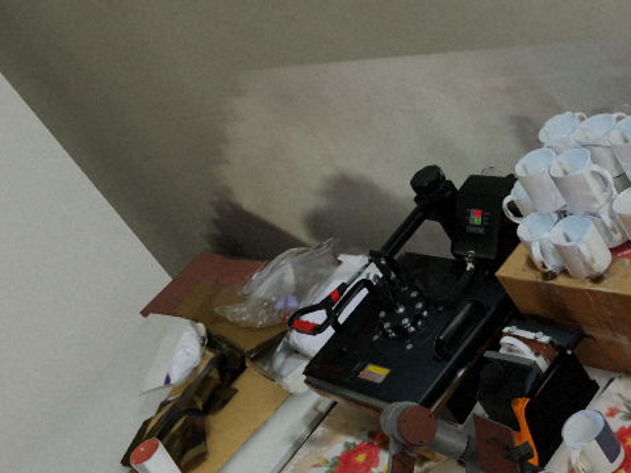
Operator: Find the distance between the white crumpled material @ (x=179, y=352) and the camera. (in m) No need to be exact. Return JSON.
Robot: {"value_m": 3.0}
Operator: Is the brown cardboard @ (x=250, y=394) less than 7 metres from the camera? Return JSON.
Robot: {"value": true}
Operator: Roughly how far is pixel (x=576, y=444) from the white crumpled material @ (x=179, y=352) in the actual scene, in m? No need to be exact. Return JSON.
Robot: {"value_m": 1.3}
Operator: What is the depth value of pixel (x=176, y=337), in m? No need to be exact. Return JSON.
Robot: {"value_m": 3.1}
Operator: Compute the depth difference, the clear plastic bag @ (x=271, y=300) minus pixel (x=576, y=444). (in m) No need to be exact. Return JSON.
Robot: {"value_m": 1.0}
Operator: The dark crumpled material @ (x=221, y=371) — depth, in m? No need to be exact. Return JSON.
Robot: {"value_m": 3.0}
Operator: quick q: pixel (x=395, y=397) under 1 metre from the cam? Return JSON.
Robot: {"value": false}
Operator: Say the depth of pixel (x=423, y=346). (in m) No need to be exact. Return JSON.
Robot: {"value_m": 2.4}
